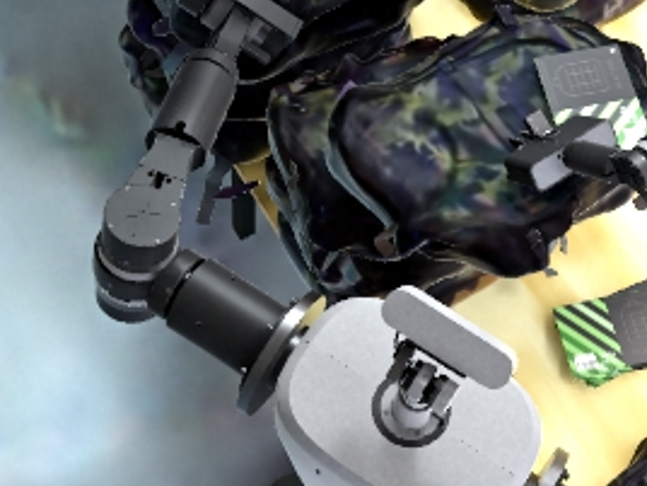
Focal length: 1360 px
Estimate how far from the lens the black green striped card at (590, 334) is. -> 2.46 meters
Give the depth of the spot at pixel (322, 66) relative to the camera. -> 2.39 meters
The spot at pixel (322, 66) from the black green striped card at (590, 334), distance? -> 0.68 meters
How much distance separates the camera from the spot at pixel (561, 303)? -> 2.50 meters
